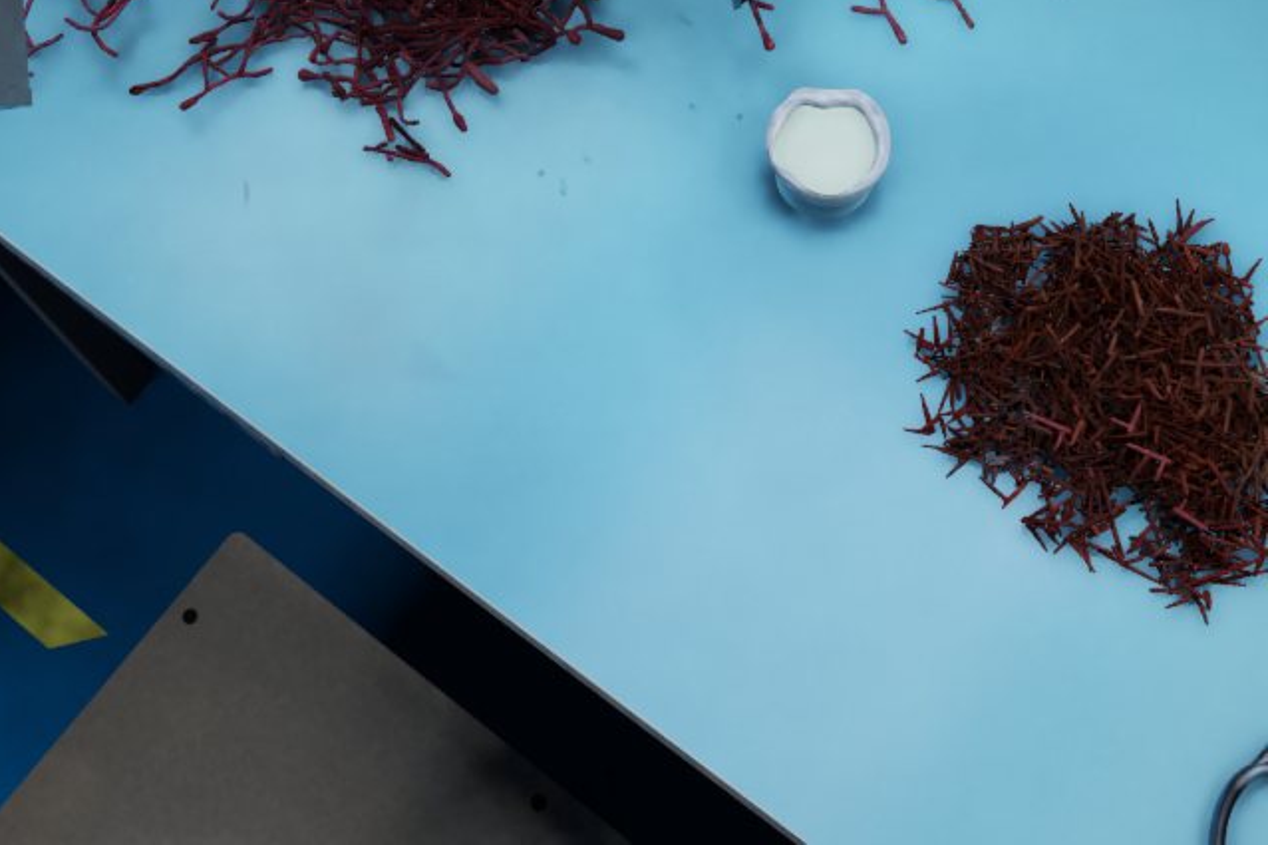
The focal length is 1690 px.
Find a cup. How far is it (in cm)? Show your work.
Position in the image: (849, 144)
Edges: (827, 89), (827, 218)
Span in the image = 218 - 89 = 129 px
Real span ≈ 5.8 cm
Depth = focal length · real span / span in the image = 1690 · 5.8 / 129 = 76.0 cm
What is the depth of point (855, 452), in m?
0.727
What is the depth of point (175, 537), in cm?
152.4
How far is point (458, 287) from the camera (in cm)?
78.0
